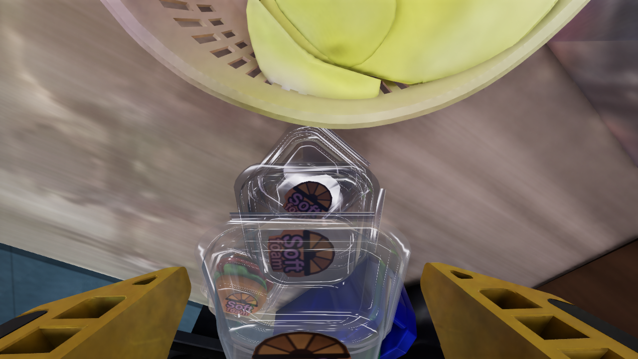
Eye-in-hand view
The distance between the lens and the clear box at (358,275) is 73 millimeters.
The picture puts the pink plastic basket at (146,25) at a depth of 87 millimeters.
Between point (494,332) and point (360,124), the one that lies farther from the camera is point (360,124).
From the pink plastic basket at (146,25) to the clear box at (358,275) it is 117 millimeters.
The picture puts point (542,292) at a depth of 70 millimeters.
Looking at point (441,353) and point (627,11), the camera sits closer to point (627,11).
